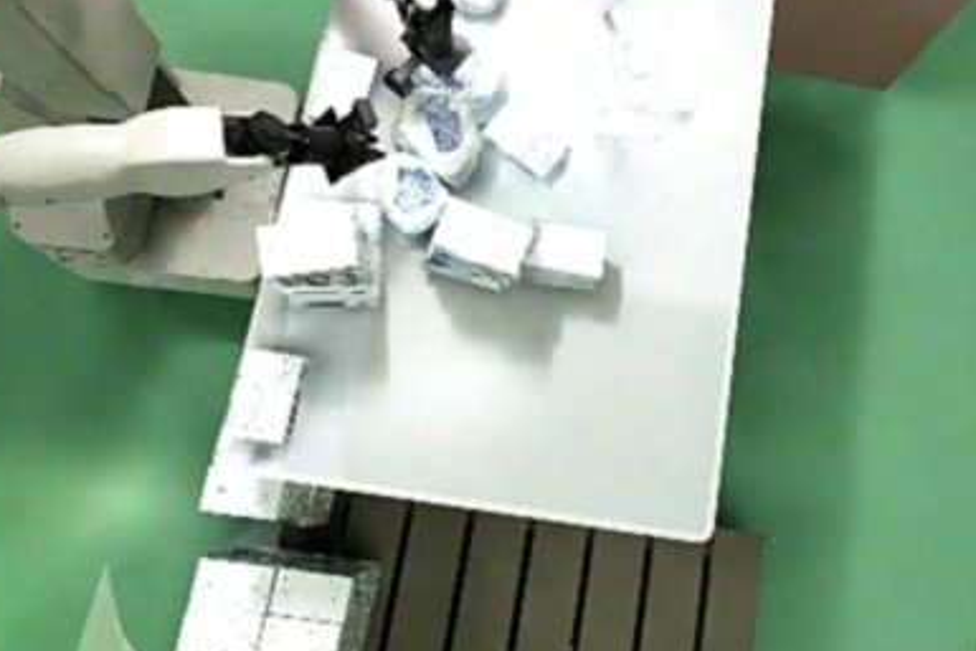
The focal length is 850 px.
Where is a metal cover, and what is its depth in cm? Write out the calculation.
Position in the image: (272, 368)
Edge pixels: (258, 440), (276, 354)
Size in pixels = sqrt((276 - 258)^2 + (440 - 354)^2) = 88 px
Actual size ≈ 13.5 cm
Distance = focal length * actual size / size in pixels = 850 * 13.5 / 88 = 130.4 cm
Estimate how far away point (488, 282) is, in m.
1.427
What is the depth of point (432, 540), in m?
1.941
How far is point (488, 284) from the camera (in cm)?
142.6
